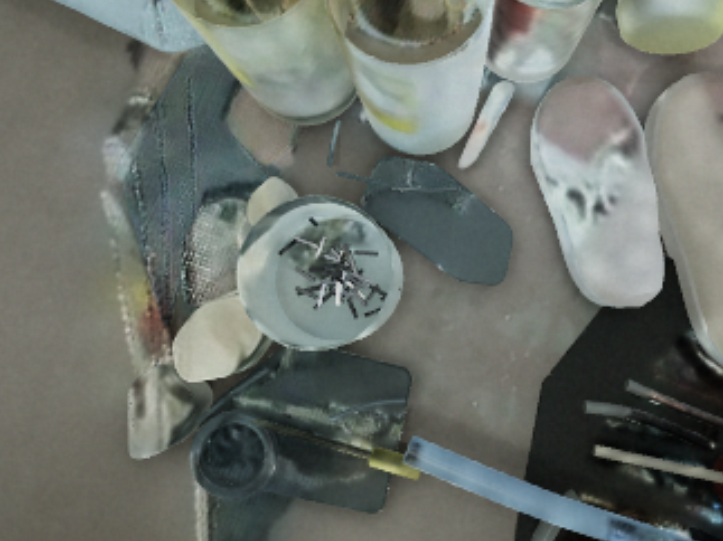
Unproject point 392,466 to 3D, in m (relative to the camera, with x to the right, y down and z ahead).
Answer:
(0.022, 0.119, 0.302)

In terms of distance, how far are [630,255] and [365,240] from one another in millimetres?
167

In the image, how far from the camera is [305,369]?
1.074 feet

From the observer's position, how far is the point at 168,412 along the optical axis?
1.050 feet

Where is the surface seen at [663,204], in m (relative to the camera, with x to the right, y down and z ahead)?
(0.195, -0.042, 0.286)

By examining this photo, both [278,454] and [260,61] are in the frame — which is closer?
[260,61]

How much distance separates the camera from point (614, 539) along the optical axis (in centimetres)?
25.5

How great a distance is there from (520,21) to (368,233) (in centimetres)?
15.7

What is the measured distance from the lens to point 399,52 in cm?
24.5

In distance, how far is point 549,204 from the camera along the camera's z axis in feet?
1.016

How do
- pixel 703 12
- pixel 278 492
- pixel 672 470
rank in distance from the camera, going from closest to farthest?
pixel 703 12
pixel 672 470
pixel 278 492

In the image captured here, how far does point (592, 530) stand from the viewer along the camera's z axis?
0.257 m

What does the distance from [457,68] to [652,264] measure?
161 millimetres

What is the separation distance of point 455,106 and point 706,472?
0.871ft

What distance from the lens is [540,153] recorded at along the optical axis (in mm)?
300

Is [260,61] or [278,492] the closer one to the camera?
[260,61]

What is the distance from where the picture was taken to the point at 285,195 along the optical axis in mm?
316
